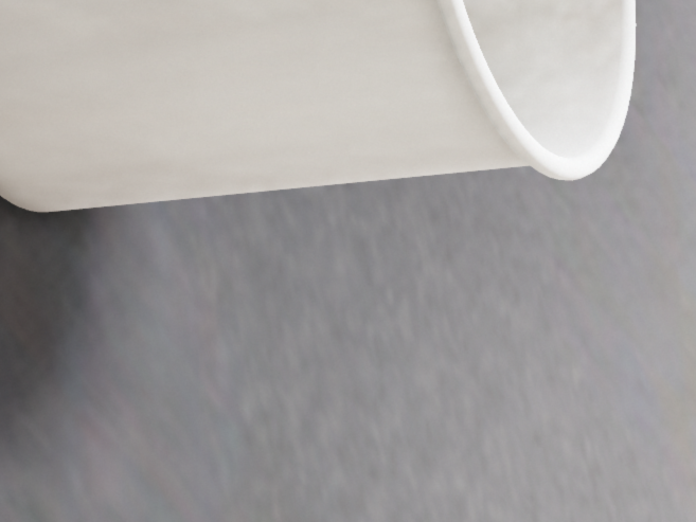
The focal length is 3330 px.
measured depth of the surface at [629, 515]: 763 millimeters
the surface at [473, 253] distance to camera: 702 millimeters
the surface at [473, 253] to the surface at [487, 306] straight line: 12 millimeters
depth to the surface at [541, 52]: 538 millimeters
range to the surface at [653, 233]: 808 millimeters
